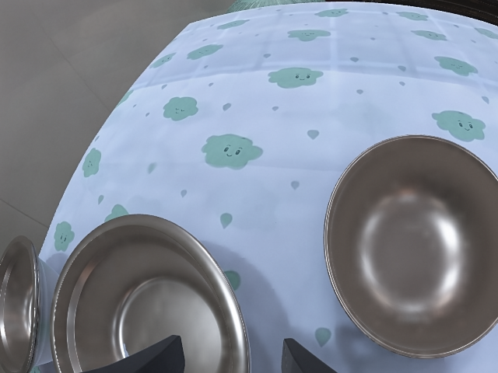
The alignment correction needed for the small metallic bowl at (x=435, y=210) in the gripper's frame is 14.5 centimeters to the right and 3.4 centimeters up.
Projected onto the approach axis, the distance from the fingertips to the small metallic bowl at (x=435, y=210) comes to 7.6 centimeters.
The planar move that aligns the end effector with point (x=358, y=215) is 8.2 centimeters to the right and 3.1 centimeters up.
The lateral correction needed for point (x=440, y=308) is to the right.
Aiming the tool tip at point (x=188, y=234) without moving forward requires 3.0 centimeters to the left and 2.4 centimeters up.
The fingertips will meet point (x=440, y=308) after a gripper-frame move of 13.0 centimeters to the right, 2.6 centimeters down and 3.7 centimeters forward.
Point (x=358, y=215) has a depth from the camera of 15.3 centimeters.
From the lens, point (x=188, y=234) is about 13.5 centimeters away.
